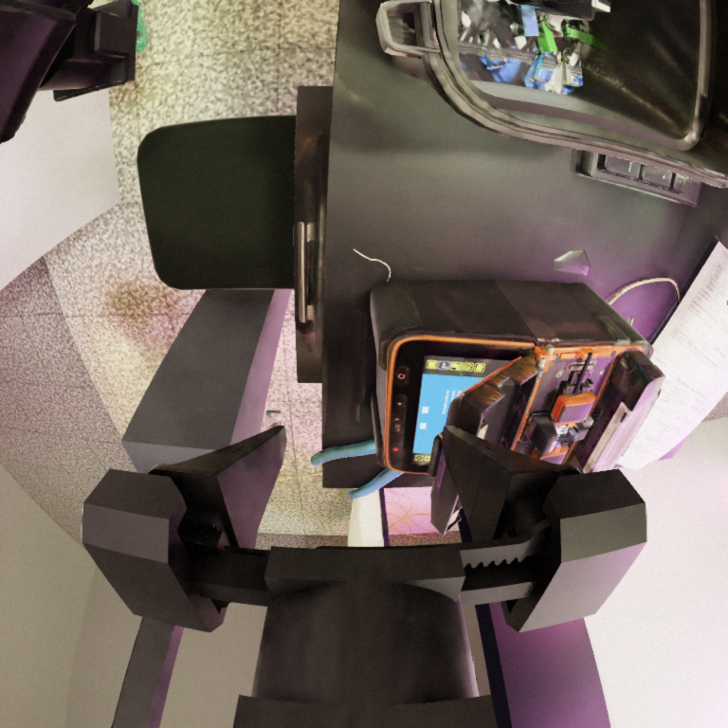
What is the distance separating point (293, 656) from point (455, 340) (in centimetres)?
18.8

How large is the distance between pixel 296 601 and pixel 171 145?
60.9 cm

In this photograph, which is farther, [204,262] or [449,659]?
[204,262]

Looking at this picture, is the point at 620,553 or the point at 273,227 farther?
the point at 273,227

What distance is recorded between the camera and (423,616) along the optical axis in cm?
7.1

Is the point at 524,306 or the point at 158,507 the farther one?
the point at 524,306

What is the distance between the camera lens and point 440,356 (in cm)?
22.7

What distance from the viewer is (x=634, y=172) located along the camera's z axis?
0.20 m

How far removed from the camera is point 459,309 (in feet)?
0.79

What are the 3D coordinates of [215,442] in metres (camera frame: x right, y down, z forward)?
(-0.168, 0.089, 0.396)

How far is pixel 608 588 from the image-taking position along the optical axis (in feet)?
0.31

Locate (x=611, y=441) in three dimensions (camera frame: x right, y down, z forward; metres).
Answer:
(0.180, 0.056, 0.227)

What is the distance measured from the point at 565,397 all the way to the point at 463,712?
0.695ft

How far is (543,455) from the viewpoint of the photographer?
24.9 centimetres

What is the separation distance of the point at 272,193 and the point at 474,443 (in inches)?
20.09

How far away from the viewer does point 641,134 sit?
0.12m

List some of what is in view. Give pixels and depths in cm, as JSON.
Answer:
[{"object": "small faceted wedge", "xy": [577, 265], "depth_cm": 27.1}, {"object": "blue handled wire stripper", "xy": [344, 449], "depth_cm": 38.0}]

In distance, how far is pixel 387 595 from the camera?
7.4 centimetres
